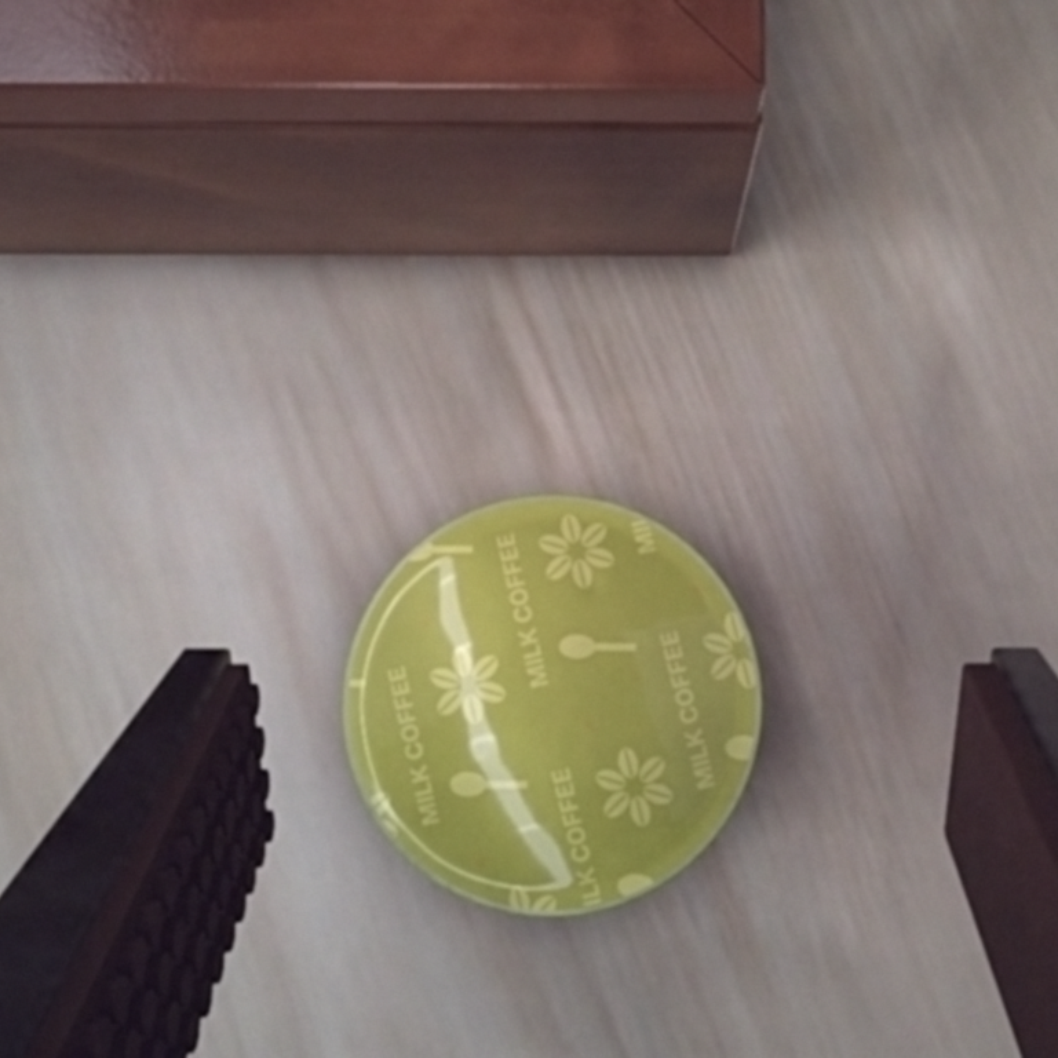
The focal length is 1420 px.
| the green topped coffee capsule seen at (492, 678)_width | 5 cm. |
